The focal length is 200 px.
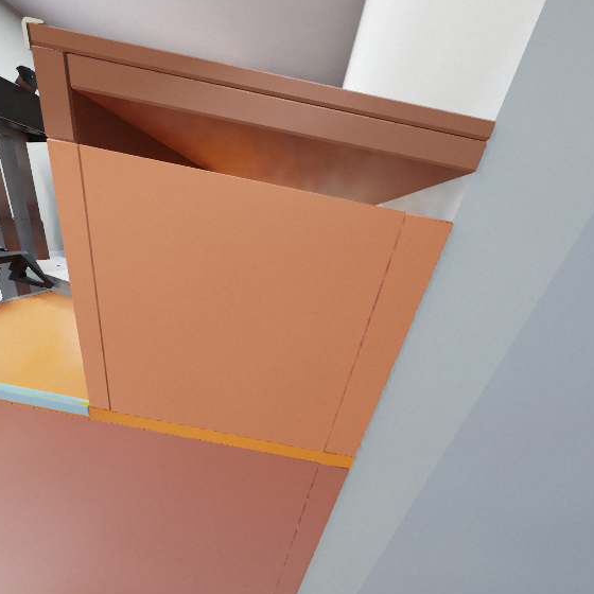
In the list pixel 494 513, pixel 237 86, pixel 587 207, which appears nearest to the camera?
pixel 237 86

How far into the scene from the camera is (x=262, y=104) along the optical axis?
0.458 ft

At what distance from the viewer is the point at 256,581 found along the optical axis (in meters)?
0.355

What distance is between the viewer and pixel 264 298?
0.186m

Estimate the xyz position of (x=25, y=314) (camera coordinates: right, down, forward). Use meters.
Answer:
(-0.507, 0.031, 0.364)

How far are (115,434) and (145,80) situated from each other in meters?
0.365

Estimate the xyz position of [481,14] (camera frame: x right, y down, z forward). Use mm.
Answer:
(163, -252, 179)

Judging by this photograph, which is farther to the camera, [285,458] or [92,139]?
[285,458]

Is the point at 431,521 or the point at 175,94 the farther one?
the point at 431,521

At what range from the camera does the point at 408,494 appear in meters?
0.273

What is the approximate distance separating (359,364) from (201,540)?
39.9 centimetres

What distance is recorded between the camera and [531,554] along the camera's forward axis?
306mm

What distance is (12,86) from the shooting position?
634mm

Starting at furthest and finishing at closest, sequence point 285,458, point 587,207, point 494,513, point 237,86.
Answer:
1. point 494,513
2. point 285,458
3. point 587,207
4. point 237,86

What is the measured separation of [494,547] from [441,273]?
0.434m

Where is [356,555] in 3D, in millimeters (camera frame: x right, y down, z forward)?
(93, 404, 324)

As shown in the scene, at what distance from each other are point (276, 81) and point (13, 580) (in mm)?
928

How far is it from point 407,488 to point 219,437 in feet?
0.830

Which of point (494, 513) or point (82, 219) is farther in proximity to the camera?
point (494, 513)

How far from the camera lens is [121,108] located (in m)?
0.158

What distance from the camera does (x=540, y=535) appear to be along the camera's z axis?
11.45 inches

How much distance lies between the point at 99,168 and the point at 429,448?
43.1 centimetres

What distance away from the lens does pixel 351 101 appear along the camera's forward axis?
0.452ft
